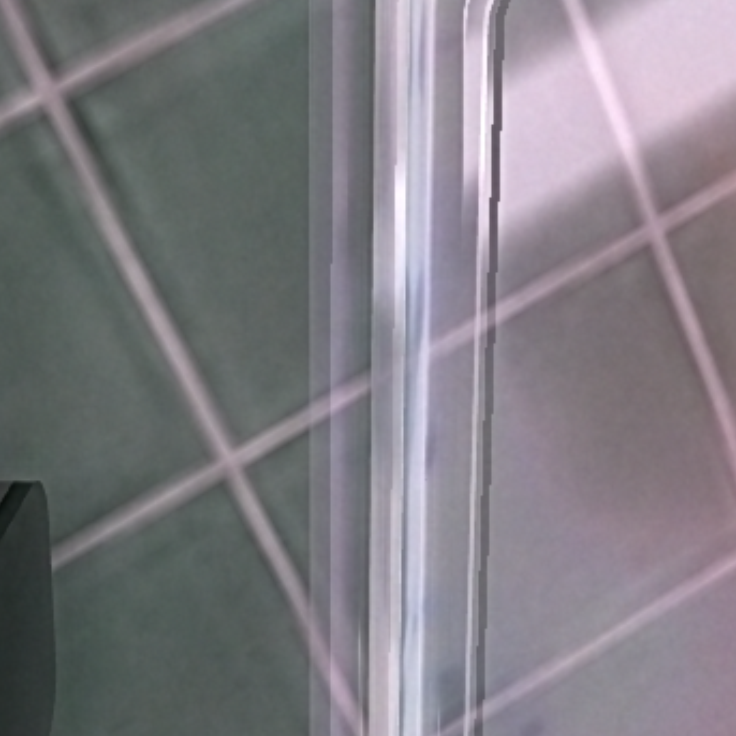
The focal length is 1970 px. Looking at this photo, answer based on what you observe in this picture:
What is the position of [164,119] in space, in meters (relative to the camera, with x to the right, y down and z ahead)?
(-0.018, -0.022, 0.173)

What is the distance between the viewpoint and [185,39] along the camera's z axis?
0.172 meters

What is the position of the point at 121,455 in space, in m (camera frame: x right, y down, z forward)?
(-0.023, 0.008, 0.181)

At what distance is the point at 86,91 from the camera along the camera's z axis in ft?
0.558

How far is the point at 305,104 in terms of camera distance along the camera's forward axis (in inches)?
6.99

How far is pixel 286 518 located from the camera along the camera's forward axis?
0.189 metres

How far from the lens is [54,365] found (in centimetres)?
17.6

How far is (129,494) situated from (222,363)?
0.015 m

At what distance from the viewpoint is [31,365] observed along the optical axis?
0.175 m

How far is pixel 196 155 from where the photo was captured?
17.5 cm

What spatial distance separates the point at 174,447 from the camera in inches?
7.19

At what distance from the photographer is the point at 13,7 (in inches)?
6.52

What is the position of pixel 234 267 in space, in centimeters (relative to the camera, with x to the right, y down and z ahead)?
(-1.2, -0.9, 18.0)
